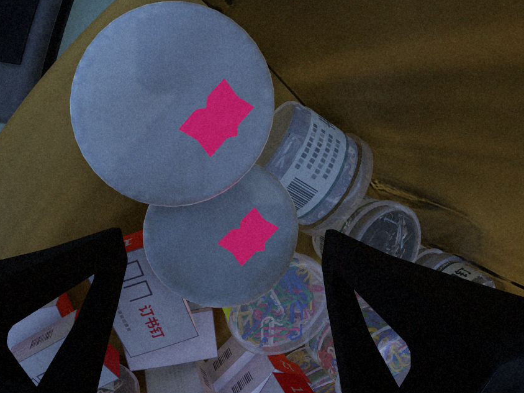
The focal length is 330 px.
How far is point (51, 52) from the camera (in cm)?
67.2
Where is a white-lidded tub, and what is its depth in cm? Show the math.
Location: (216, 130)
Edge pixels: (198, 142), (238, 97)
Size in the image = sqrt((238 - 198)^2 + (142 - 97)^2) = 60 px
Actual size: about 1.7 cm
Depth = focal length * actual size / size in the image = 330 * 1.7 / 60 = 9.3 cm
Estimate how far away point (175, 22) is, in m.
0.081
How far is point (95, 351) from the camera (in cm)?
7.7
